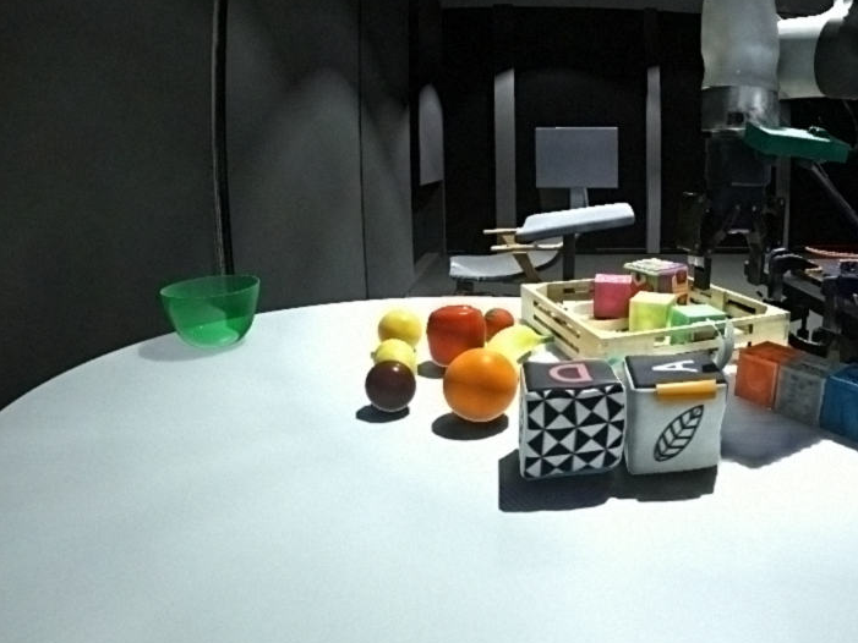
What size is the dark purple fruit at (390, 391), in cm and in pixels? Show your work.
Real span ≈ 5.2 cm
Edges: (390, 359), (390, 411)
Span in pixels = 411 − 359 = 52 px
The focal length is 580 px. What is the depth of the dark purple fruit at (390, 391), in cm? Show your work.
Depth = focal length × real span ÷ span in pixels = 580 × 5.2 ÷ 52 = 58.0 cm
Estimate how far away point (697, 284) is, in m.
0.603
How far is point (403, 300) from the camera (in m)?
1.031
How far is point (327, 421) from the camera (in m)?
0.534
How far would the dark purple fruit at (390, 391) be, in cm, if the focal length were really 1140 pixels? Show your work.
Depth = focal length × real span ÷ span in pixels = 1140 × 5.2 ÷ 52 = 114.0 cm
